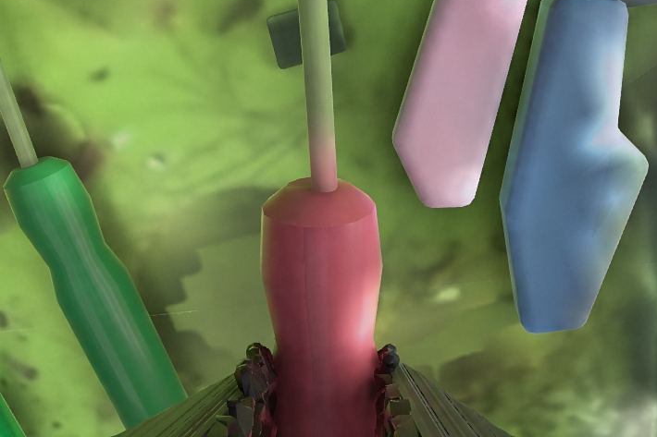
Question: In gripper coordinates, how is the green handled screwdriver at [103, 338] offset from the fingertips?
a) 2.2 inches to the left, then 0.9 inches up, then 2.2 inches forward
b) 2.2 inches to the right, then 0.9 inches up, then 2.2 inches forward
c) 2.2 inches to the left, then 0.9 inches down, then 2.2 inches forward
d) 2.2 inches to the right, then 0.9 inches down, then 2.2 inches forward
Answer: c

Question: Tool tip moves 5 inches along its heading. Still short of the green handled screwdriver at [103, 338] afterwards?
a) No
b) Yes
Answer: a

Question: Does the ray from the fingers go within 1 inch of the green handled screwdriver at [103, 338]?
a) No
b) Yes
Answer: a

